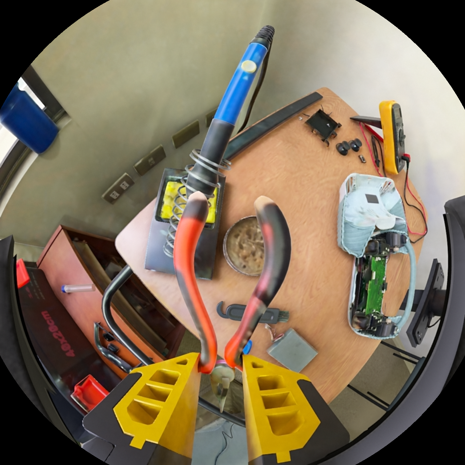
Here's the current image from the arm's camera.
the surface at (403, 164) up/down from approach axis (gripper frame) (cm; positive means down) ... -16.3
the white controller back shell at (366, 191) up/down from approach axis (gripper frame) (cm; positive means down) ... -9.1
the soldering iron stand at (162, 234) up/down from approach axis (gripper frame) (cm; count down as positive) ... -4.0
